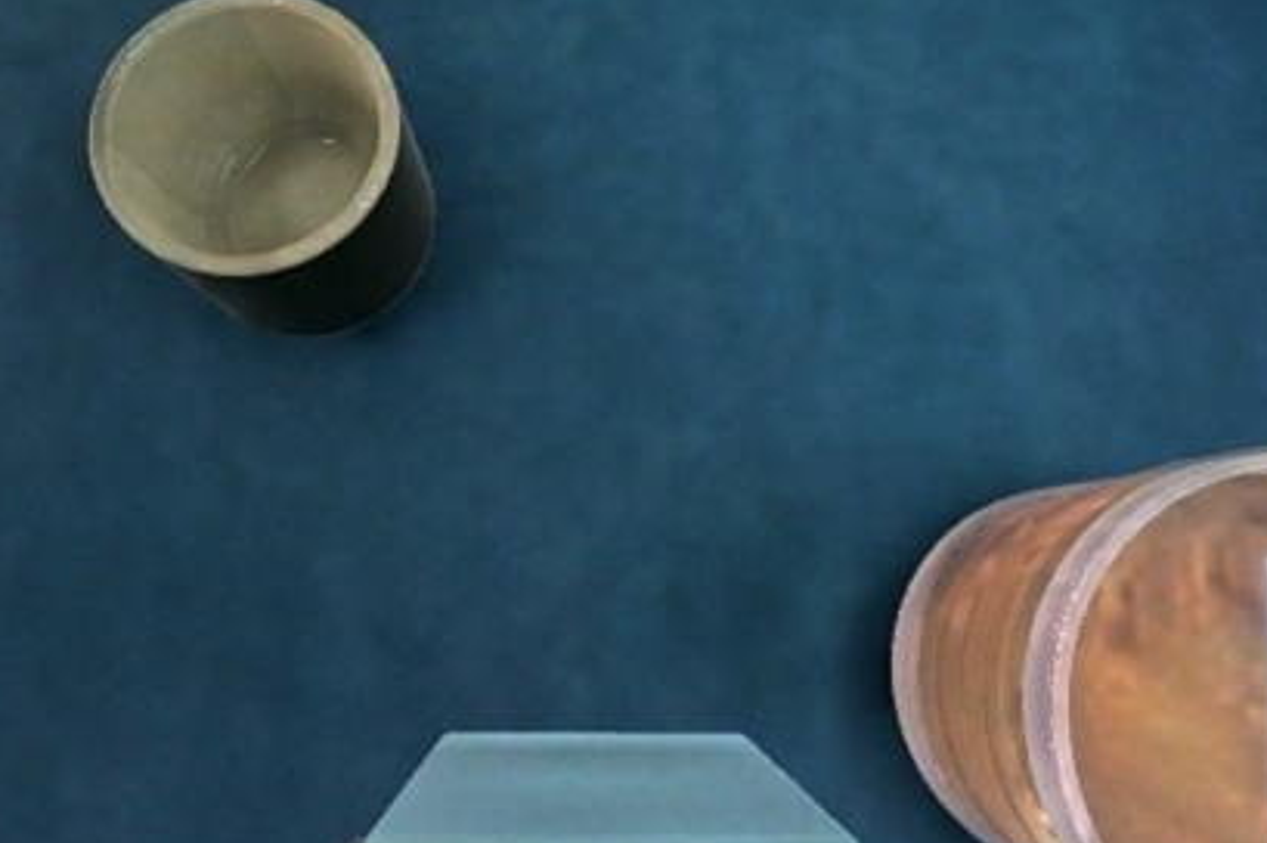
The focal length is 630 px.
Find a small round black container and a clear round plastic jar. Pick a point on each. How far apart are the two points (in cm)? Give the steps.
Small round black container: at (292, 206), depth ≈ 14.7 cm
Clear round plastic jar: at (1113, 723), depth ≈ 9.5 cm
Offset across the image ≈ 17.8 cm
Depth offset = 14.7 − 9.5 = 5.2 cm
Total distance = √(offset across the image² + depth offset²) = √(17.8² + 5.2²) = 18.5 cm
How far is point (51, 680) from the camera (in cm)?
14.3
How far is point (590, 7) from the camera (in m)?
0.17
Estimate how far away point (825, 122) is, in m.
0.16
